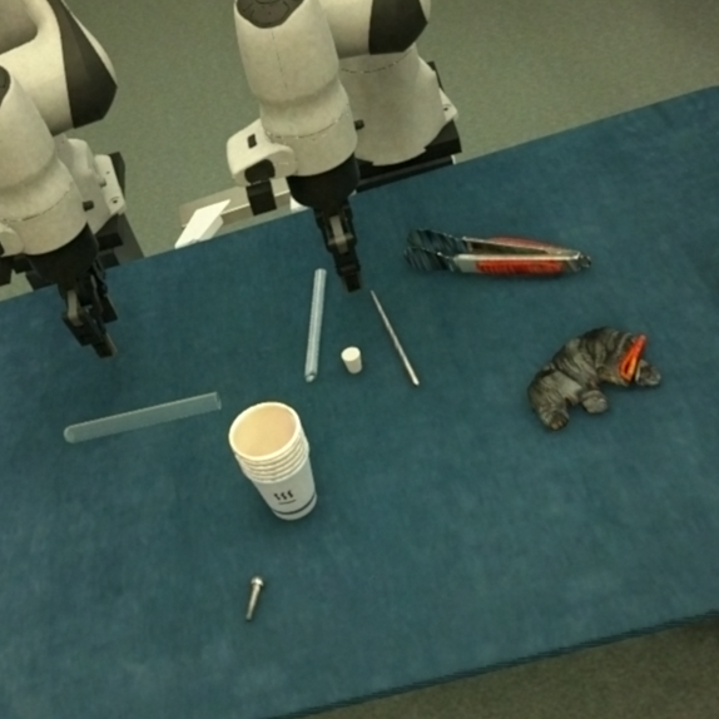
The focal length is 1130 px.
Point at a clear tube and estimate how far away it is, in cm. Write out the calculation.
Location: (211, 398)
Edges: (64, 436), (220, 400)
Size in pixels = √((220 − 64)² + (436 − 400)²) = 160 px
Actual size ≈ 20.2 cm
Distance from the camera = focal length × actual size ÷ size in pixels = 1130 × 20.2 ÷ 160 = 142.7 cm
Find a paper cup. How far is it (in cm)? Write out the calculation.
Location: (274, 424)
Edges: (230, 432), (298, 432)
Size in pixels = 298 − 230 = 68 px
Actual size ≈ 7.3 cm
Distance from the camera = focal length × actual size ÷ size in pixels = 1130 × 7.3 ÷ 68 = 121.3 cm
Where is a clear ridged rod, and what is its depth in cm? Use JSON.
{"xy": [318, 313], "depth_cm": 141.6}
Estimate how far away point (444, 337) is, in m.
1.35
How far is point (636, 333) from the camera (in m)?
1.27
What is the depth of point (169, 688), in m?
1.14
